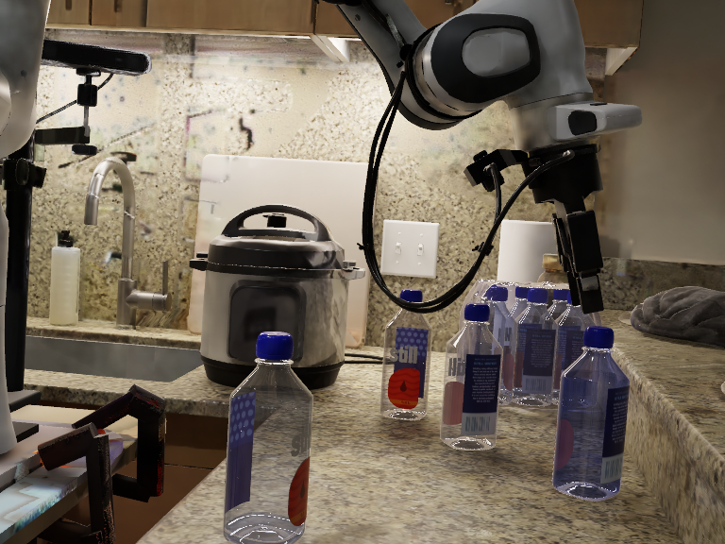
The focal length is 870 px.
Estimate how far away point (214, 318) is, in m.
1.343
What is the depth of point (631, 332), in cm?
141.0
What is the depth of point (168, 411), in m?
1.256
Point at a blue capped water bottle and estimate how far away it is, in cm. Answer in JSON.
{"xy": [481, 370], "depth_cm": 106.6}
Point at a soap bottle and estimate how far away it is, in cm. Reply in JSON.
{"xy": [66, 276], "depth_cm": 181.4}
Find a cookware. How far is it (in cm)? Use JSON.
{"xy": [267, 251], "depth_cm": 130.3}
